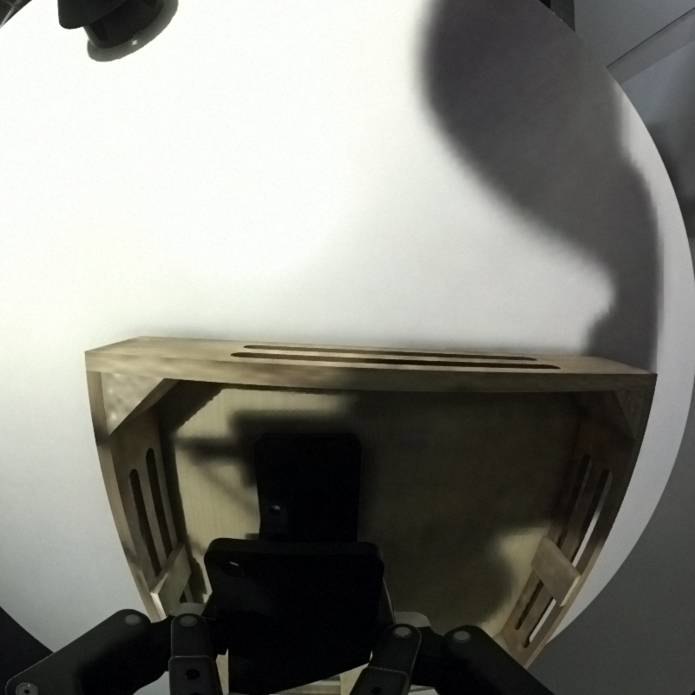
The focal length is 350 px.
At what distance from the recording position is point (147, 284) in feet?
0.534

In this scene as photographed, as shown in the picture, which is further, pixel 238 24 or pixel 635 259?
pixel 635 259

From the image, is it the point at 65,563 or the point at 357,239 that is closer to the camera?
the point at 357,239

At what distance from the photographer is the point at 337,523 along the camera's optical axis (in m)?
0.179

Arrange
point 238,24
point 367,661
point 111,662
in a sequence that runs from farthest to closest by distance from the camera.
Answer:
point 238,24 > point 367,661 > point 111,662

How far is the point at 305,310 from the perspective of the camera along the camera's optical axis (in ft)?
0.560

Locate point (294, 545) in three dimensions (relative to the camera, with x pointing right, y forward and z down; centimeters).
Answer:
(-1.5, 9.1, 5.9)

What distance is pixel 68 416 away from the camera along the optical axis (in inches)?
6.72

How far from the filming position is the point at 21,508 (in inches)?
7.07

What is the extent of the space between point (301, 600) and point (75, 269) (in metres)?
0.206

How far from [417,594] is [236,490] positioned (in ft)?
0.502

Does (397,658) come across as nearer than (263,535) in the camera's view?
Yes

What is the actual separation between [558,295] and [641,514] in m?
0.246

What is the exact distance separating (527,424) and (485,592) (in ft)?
0.480

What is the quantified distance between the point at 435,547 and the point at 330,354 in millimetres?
153

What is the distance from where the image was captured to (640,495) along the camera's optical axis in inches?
8.38

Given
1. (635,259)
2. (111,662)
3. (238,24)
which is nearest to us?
(111,662)

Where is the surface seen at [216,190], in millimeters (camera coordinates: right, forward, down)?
(-67, 158, -81)

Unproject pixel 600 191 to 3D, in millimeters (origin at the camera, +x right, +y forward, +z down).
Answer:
(168, 170, -101)

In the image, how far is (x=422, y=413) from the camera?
18.1 cm

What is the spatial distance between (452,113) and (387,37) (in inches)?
2.51

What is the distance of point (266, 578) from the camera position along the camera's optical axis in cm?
8.8

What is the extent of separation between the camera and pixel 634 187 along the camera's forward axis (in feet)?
0.559
